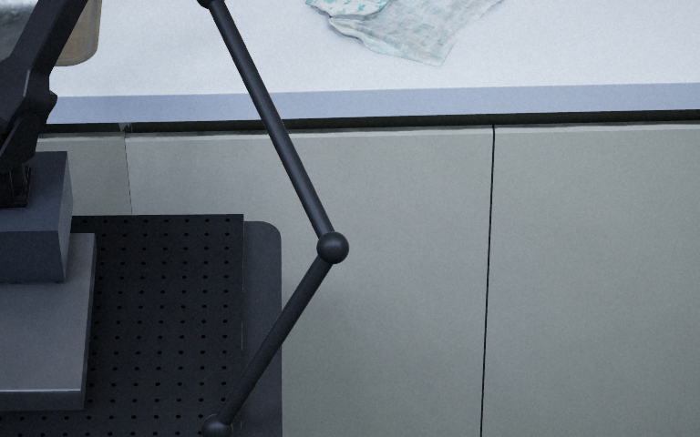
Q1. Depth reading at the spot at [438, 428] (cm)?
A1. 317 cm.

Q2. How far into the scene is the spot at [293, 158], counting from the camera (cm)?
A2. 243 cm from the camera.

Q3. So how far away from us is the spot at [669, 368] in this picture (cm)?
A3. About 310 cm.

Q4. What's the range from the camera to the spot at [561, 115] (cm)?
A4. Looks like 281 cm.

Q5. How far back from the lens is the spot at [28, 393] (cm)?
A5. The camera is 249 cm from the spot at [28, 393].

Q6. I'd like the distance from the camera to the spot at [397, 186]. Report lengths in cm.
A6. It's roughly 286 cm from the lens.

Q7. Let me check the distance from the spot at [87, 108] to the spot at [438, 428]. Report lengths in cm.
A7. Around 75 cm.

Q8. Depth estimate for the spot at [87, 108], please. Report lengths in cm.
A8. 275 cm.

